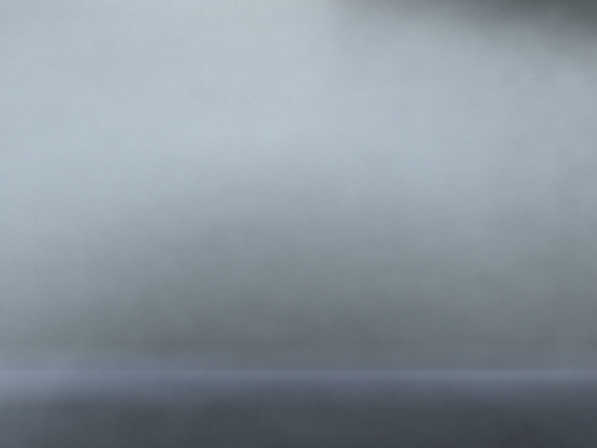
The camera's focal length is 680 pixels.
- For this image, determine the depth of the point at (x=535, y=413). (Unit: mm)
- 78 mm
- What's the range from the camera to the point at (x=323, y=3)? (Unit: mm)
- 267 mm
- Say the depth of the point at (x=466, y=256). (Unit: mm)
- 96 mm
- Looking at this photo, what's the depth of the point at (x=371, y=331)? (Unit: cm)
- 8.1 cm
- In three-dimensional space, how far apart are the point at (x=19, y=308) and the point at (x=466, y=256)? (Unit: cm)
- 5.9 cm
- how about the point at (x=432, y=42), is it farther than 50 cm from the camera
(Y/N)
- N
